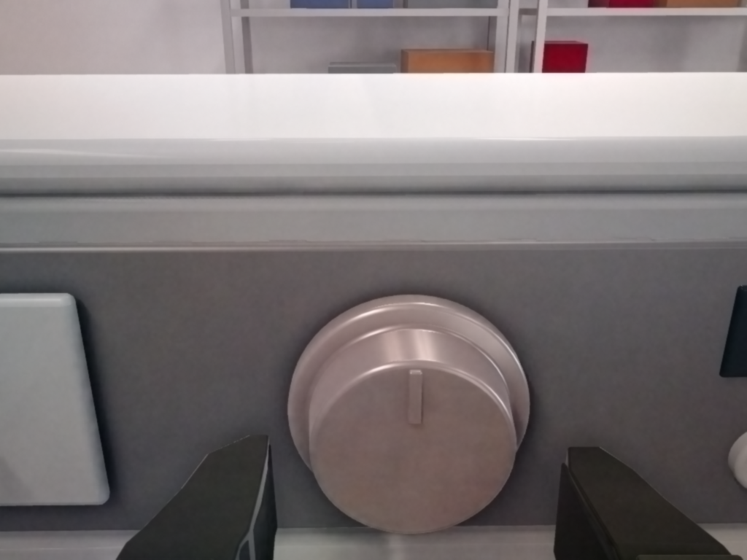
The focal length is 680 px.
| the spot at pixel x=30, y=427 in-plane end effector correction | left 0.078m, up 0.003m |
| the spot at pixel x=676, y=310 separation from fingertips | 0.062m |
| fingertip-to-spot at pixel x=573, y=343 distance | 0.042m |
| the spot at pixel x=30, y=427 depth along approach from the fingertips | 0.011m |
